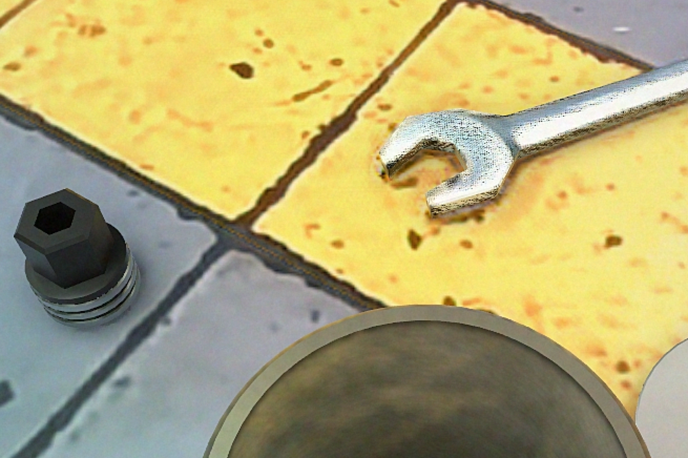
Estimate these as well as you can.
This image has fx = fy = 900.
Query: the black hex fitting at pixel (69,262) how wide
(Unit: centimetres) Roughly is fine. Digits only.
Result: 3
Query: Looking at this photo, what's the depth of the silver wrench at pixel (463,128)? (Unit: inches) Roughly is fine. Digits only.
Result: 13
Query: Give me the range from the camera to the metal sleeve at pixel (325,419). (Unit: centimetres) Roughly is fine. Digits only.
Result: 16
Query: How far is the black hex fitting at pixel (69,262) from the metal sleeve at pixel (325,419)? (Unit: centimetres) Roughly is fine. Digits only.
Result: 14
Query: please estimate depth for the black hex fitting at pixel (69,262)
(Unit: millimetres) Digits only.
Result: 270
